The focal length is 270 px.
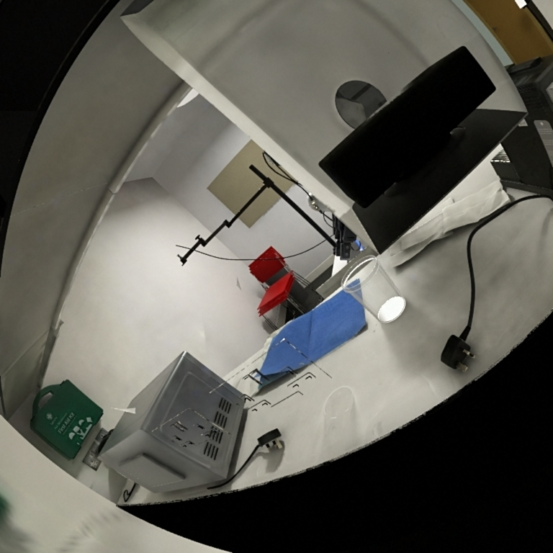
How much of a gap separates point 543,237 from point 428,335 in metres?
0.30

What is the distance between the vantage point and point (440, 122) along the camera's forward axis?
196 mm

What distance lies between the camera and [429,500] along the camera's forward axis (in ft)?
1.59

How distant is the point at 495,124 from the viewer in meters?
0.20

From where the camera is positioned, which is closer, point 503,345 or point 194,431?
point 503,345

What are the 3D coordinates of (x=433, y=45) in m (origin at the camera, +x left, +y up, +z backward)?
(-0.197, 0.290, -0.214)

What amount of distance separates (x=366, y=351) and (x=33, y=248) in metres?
0.72

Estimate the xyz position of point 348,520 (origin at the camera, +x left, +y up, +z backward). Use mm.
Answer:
(-208, -700, -543)

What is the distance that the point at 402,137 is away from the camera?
0.21 meters

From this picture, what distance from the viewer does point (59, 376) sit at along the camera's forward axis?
1071mm

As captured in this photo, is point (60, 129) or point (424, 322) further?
point (424, 322)

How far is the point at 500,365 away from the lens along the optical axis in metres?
0.28

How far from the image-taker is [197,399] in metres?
0.63

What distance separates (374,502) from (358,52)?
89.1 centimetres

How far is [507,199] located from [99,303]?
2129mm

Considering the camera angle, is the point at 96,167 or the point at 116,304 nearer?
the point at 96,167

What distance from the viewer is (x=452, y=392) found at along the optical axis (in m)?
0.32
